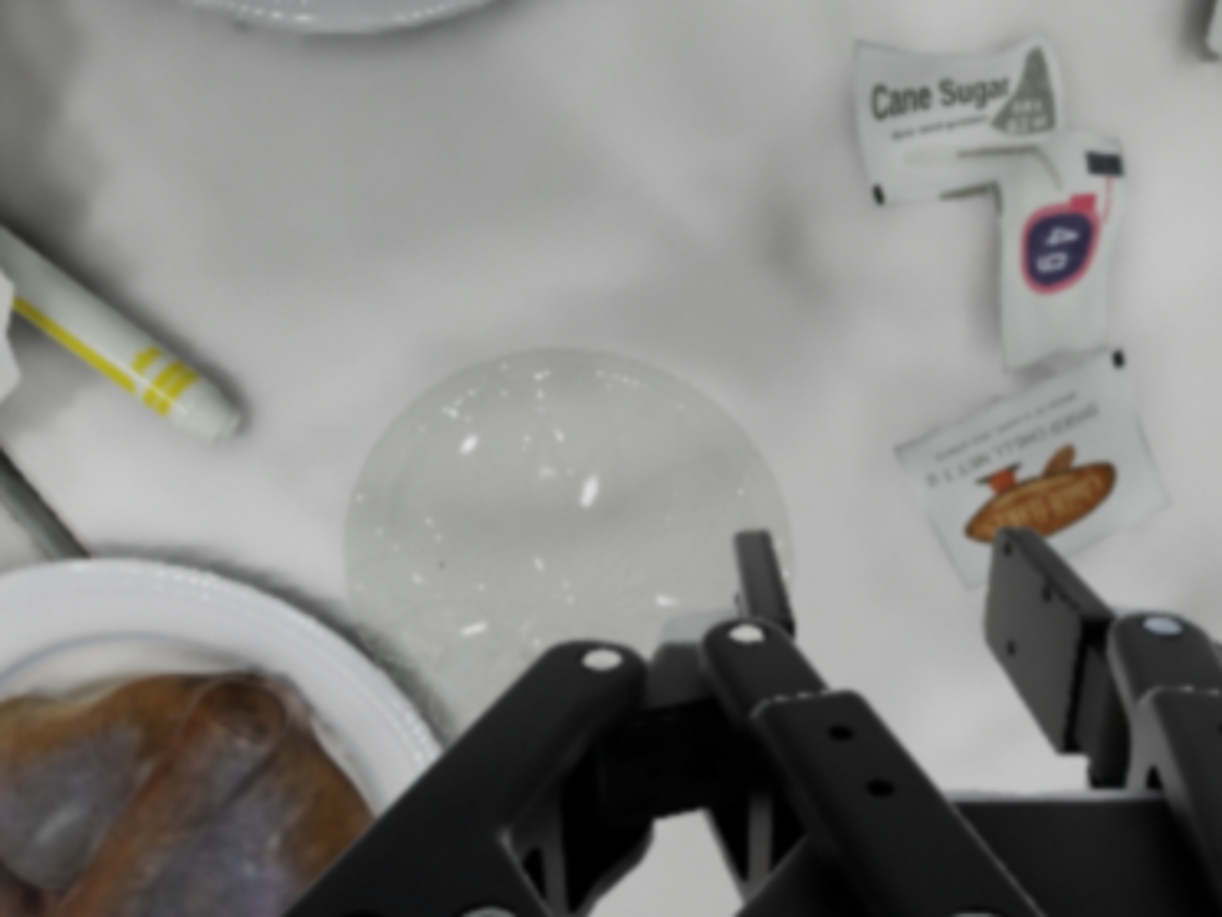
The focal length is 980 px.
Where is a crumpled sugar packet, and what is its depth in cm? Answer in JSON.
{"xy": [1052, 221], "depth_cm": 23.6}
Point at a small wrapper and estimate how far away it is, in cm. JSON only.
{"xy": [918, 139], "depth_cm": 23.5}
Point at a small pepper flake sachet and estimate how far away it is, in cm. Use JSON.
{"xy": [1069, 442], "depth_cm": 26.3}
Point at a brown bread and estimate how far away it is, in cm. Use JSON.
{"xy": [103, 908], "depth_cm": 26.0}
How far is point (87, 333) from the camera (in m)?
0.243
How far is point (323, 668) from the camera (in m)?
0.276
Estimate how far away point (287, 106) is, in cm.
24.0
